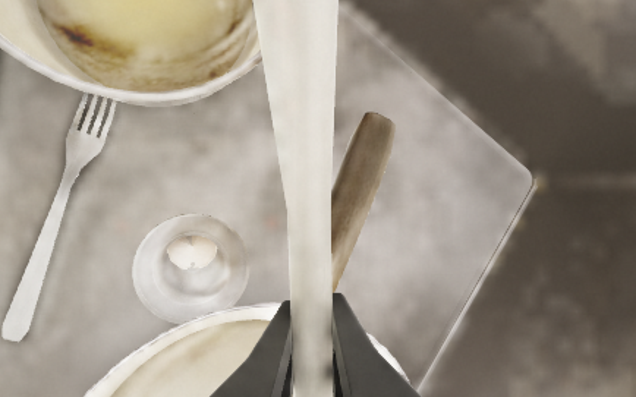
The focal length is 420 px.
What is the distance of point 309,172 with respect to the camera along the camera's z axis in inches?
3.13

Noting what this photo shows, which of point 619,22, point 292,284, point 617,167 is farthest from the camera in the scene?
point 617,167

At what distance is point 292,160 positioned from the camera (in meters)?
0.077

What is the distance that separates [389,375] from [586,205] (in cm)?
37.4

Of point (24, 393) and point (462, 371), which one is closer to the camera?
point (24, 393)

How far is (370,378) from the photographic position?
7.8 cm

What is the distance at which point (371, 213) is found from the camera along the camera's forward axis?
39.1cm

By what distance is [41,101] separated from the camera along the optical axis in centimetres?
30.3

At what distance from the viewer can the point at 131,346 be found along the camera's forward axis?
1.111 feet

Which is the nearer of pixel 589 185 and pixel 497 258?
pixel 589 185

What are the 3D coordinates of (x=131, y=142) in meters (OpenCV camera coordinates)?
(-0.147, -0.044, 0.326)

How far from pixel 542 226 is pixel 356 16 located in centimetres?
26.4

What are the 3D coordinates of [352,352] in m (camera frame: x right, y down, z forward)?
(0.007, 0.032, 0.087)

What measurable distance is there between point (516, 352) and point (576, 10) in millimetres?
263

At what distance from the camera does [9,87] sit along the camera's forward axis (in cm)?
29.5

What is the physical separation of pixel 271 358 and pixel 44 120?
0.301 meters

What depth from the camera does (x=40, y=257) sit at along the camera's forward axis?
0.989 feet
